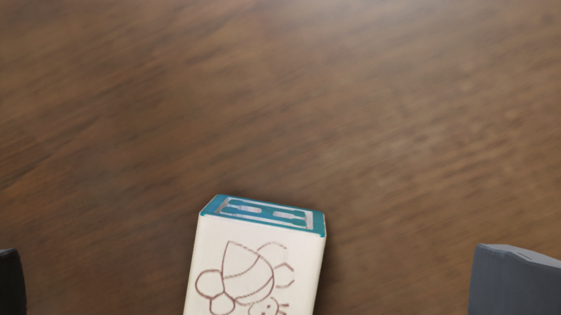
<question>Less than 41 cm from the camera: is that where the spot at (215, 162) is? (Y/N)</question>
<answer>Y.</answer>
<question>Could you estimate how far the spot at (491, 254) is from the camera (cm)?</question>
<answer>Approximately 9.0 cm.</answer>
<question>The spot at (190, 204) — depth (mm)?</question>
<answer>Approximately 173 mm.</answer>
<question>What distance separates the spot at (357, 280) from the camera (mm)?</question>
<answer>Approximately 173 mm.</answer>
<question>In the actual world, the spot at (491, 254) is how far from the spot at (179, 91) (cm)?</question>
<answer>Approximately 10.4 cm.</answer>
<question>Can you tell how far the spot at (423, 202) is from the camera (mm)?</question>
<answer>Approximately 170 mm.</answer>
